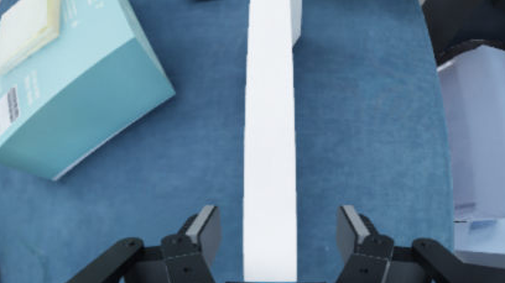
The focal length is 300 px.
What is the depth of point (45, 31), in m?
0.17
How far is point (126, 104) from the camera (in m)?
0.23
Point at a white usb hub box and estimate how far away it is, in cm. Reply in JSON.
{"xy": [279, 194], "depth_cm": 13.6}
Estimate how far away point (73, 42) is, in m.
0.18
